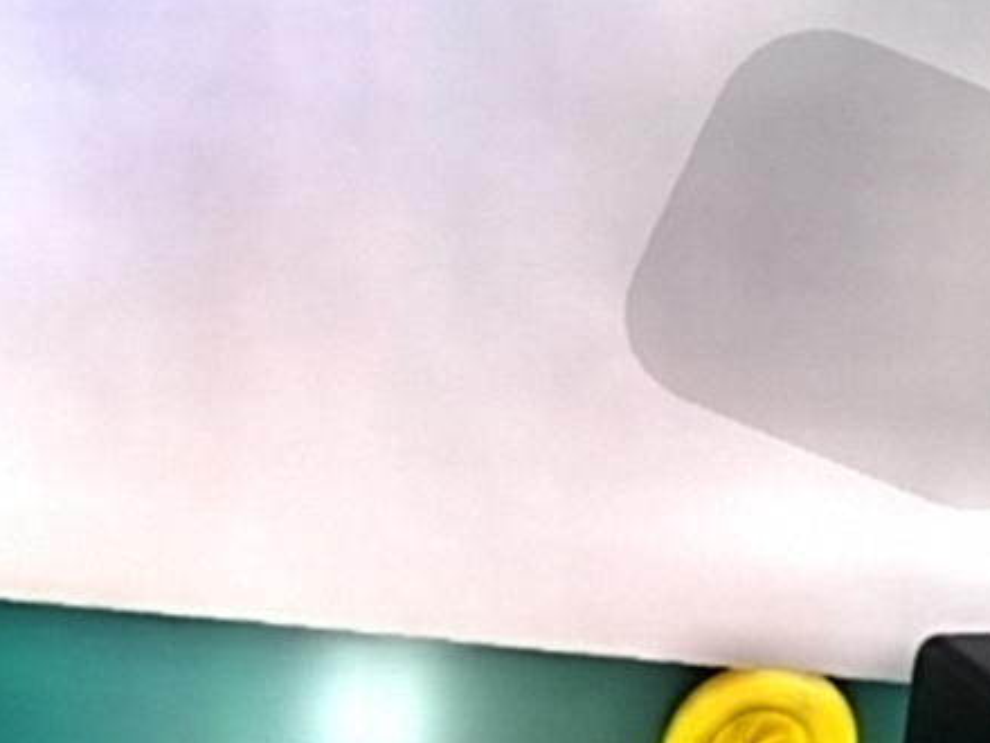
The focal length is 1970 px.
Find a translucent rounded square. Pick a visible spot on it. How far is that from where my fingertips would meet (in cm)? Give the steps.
Where the fingertips would meet: at (417, 739), depth: about 10.9 cm
Translucent rounded square: at (829, 233), depth: about 17.8 cm
Ahead = object depth - fingertip depth = 17.8 - 10.9 = 6.9 cm
Right of the fingertips: about 4.4 cm
Down from the fingertips: about -3.7 cm
Total distance = sqrt(ahead^2 + right^2 + down^2) = sqrt(6.9^2 + 4.4^2 + (-3.7)^2) = 9.0 cm
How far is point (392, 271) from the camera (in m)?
0.185
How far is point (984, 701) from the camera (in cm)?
9.7
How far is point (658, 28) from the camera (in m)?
0.175
